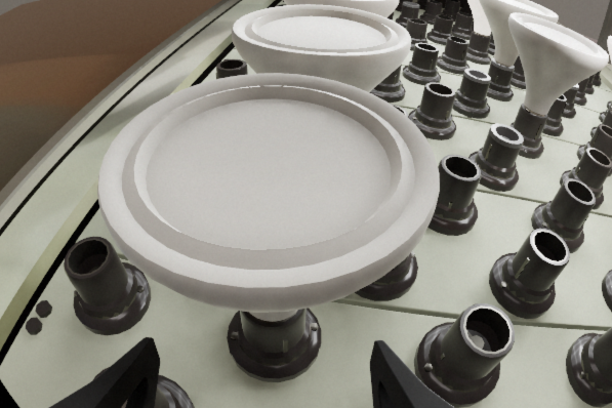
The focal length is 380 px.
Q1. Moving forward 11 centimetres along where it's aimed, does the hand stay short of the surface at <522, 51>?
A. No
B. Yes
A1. B

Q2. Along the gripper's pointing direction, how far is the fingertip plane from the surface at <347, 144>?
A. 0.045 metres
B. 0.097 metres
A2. A

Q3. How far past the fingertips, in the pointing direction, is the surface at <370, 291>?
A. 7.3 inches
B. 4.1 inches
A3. B

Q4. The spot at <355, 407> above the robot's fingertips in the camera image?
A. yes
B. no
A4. B

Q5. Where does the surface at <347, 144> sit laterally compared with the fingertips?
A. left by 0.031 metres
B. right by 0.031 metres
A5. B

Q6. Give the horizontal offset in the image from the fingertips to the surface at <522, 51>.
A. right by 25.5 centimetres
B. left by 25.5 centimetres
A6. A

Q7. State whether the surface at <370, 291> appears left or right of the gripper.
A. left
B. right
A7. B

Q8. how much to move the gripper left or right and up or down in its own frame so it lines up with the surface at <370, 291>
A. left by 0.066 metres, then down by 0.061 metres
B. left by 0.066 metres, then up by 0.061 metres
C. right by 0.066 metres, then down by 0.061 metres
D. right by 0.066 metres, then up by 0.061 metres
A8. C

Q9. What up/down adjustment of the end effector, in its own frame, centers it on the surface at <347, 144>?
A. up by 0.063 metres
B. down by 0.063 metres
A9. A

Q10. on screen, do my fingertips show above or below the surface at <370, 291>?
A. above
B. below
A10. B

